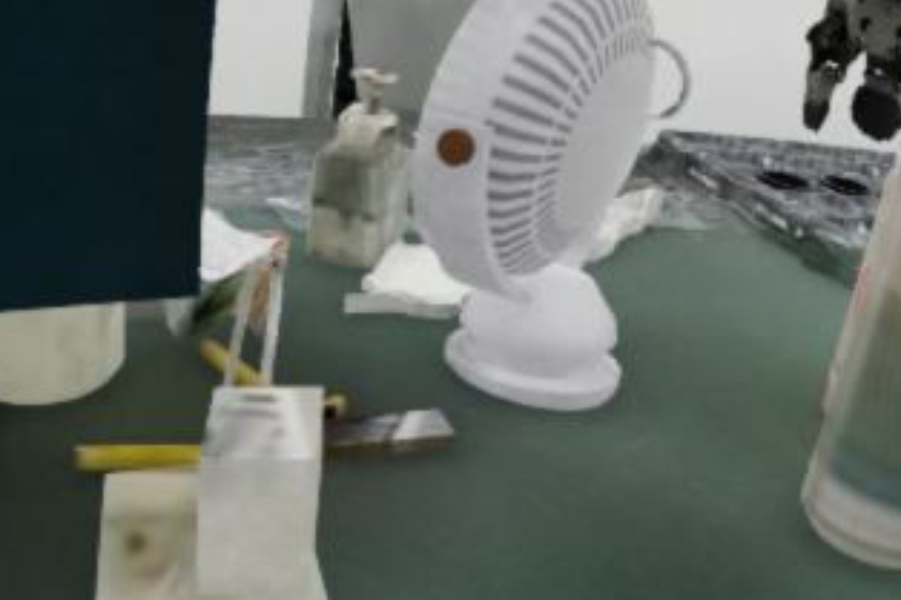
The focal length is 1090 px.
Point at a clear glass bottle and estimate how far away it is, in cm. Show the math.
Pixel: (348, 182)
Edge pixels: (352, 266), (364, 147)
Size in pixels = sqrt((364 - 352)**2 + (266 - 147)**2) = 120 px
Real size ~ 7.0 cm
Depth = focal length * real size / size in pixels = 1090 * 7.0 / 120 = 63.6 cm
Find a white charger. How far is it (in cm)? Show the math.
Pixel: (248, 529)
Edge pixels: (261, 388), (261, 594)
Size in pixels = 594 - 388 = 206 px
Real size ~ 6.2 cm
Depth = focal length * real size / size in pixels = 1090 * 6.2 / 206 = 32.8 cm
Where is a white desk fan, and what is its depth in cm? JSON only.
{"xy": [506, 159], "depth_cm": 42.2}
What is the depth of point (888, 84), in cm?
85.0
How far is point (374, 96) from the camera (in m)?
0.593
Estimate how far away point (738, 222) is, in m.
0.844
